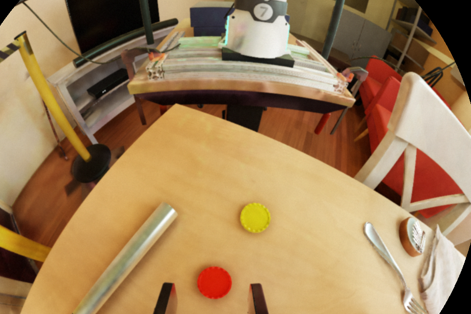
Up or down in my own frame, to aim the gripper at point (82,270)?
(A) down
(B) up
A

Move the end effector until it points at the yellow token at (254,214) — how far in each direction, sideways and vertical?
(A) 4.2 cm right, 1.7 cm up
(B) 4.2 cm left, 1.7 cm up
A

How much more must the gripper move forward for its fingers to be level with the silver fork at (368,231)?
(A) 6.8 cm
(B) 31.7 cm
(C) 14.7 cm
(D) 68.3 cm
A

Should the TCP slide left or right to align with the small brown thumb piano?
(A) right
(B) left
A

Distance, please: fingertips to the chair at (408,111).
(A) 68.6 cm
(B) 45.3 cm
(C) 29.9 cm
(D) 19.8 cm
C

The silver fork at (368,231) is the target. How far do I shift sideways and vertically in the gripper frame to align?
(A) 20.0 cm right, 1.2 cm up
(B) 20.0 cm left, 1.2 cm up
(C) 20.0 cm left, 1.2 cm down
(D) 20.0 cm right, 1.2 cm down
D

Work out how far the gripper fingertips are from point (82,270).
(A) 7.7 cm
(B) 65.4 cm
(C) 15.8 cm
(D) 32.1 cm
C

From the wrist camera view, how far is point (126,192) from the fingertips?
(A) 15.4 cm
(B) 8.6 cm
A

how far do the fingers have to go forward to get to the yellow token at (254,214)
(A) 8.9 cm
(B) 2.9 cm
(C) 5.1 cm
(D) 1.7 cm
A

